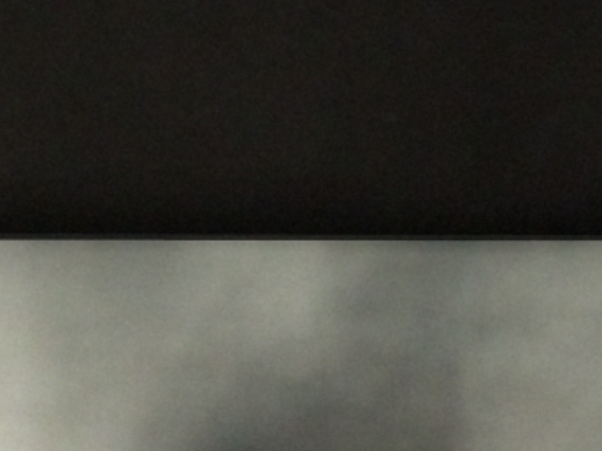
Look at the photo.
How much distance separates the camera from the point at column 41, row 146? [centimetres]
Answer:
I'd estimate 9.9 centimetres.
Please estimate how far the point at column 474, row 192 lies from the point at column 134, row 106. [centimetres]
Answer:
roughly 3.8 centimetres
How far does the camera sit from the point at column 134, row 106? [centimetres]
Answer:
Estimated at 9.9 centimetres.
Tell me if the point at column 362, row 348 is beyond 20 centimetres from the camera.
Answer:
no
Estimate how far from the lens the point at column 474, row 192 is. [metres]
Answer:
Depth: 0.103 metres.
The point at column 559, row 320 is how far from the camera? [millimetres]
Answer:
Somewhere near 98 millimetres.
